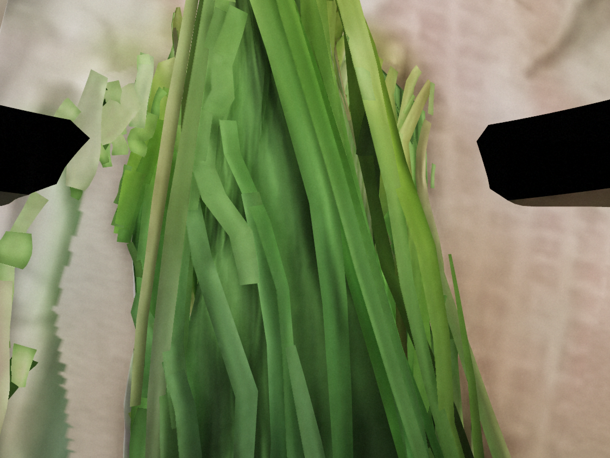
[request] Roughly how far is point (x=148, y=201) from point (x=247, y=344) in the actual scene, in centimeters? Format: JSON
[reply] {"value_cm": 9.8}
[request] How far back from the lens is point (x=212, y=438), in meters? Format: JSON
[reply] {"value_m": 0.093}
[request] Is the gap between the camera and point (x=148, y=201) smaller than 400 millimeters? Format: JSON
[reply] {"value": true}
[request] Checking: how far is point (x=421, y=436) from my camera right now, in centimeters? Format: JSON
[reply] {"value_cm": 7.6}
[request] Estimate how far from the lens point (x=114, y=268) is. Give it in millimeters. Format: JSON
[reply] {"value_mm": 185}
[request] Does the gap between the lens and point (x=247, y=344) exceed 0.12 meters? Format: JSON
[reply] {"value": false}
